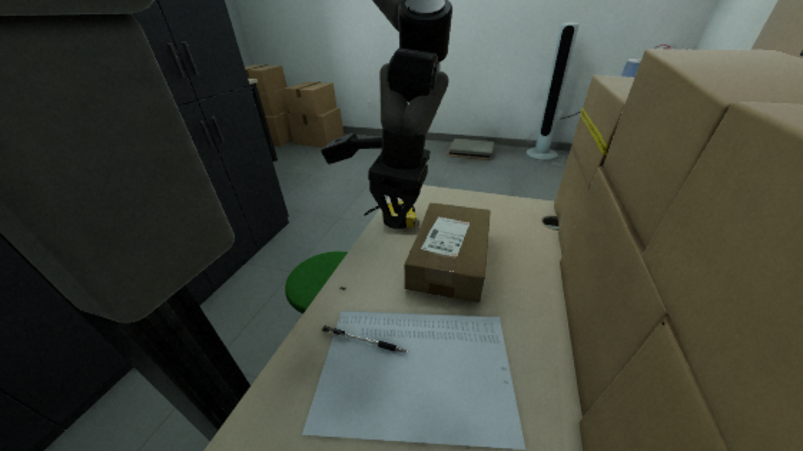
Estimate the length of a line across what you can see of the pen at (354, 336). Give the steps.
Real size: about 15.7 cm
Edge pixels: (322, 327), (407, 351)
Size in pixels = sqrt((407 - 322)^2 + (351 - 327)^2) = 88 px
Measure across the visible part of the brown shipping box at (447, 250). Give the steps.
Real size: about 14.9 cm
Edge pixels: (412, 246), (486, 256)
Size in pixels = sqrt((486 - 412)^2 + (256 - 246)^2) = 75 px
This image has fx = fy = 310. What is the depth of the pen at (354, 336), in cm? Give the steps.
Depth = focal length * real size / size in pixels = 310 * 15.7 / 88 = 55.3 cm
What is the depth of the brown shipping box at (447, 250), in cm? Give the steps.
Depth = focal length * real size / size in pixels = 310 * 14.9 / 75 = 61.6 cm
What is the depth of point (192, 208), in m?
0.371
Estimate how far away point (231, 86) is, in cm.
152.7
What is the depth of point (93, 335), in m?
1.131
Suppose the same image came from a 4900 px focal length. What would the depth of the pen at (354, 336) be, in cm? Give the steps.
Depth = focal length * real size / size in pixels = 4900 * 15.7 / 88 = 874.2 cm
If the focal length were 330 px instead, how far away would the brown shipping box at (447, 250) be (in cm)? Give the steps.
Depth = focal length * real size / size in pixels = 330 * 14.9 / 75 = 65.6 cm
